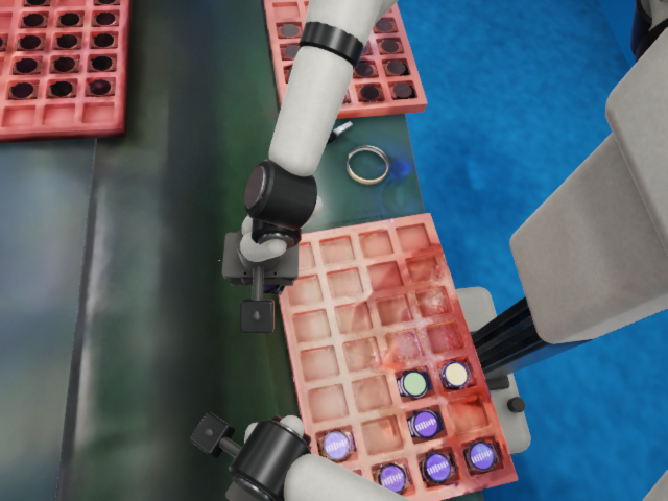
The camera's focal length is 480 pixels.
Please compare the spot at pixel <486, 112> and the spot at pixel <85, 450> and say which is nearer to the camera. the spot at pixel <85, 450>
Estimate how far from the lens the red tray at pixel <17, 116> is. 35.4 inches
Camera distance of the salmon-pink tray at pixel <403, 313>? 31.9 inches
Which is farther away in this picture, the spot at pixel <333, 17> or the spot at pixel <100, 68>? the spot at pixel <100, 68>
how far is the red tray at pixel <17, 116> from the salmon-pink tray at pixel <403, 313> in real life 31.3 inches
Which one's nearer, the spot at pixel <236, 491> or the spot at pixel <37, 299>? the spot at pixel <236, 491>
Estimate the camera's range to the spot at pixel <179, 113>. 37.8 inches
